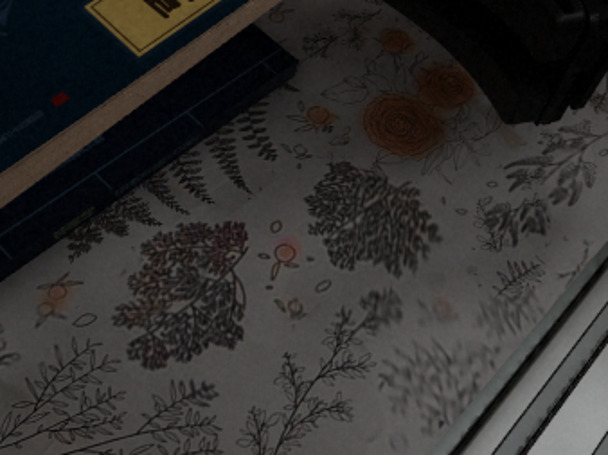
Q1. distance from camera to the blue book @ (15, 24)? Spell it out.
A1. twenty-six centimetres

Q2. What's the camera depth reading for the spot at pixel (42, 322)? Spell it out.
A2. twenty-nine centimetres

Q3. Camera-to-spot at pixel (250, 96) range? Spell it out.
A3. thirty-six centimetres

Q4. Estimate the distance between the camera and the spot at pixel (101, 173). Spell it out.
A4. thirty-two centimetres

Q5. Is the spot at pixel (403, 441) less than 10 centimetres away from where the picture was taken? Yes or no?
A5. no

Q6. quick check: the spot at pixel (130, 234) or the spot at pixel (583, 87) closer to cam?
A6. the spot at pixel (583, 87)

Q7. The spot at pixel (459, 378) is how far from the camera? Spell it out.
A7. thirty-one centimetres

